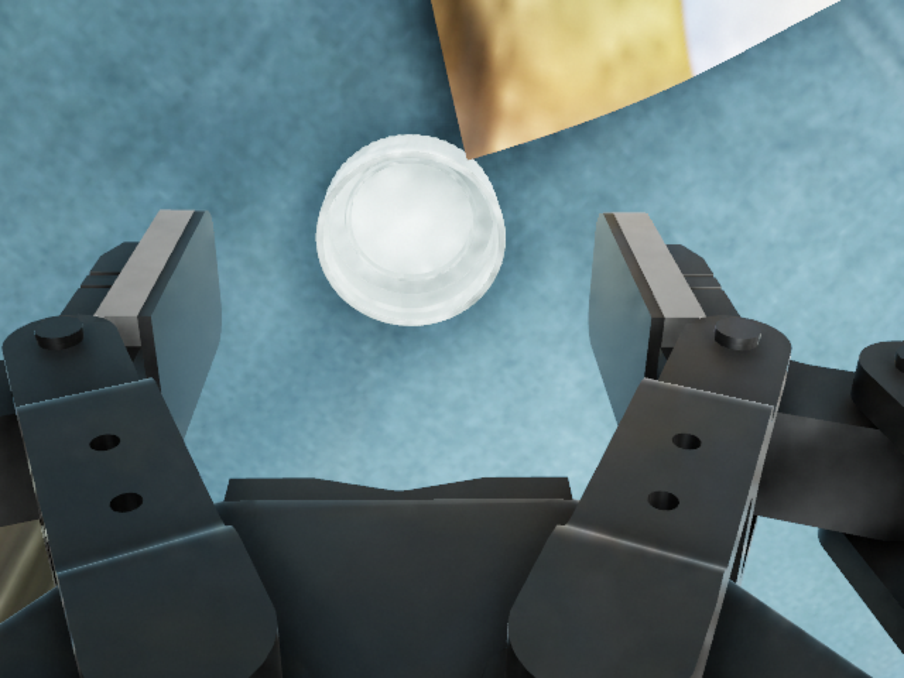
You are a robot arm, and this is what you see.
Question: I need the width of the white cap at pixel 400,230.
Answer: 3.3 cm.

